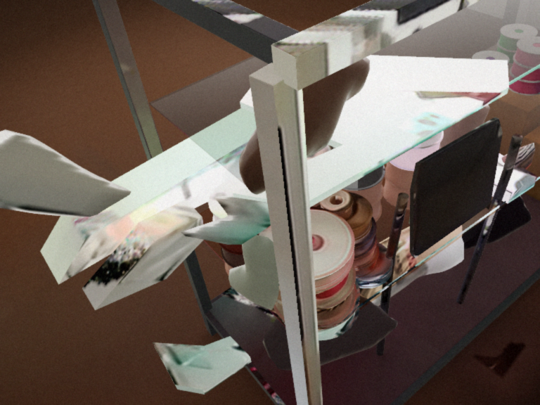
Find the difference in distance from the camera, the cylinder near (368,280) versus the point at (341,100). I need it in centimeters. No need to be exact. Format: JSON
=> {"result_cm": 21}
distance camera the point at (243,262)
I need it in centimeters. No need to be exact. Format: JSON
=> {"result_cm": 91}
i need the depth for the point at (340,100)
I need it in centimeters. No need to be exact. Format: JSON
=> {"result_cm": 70}
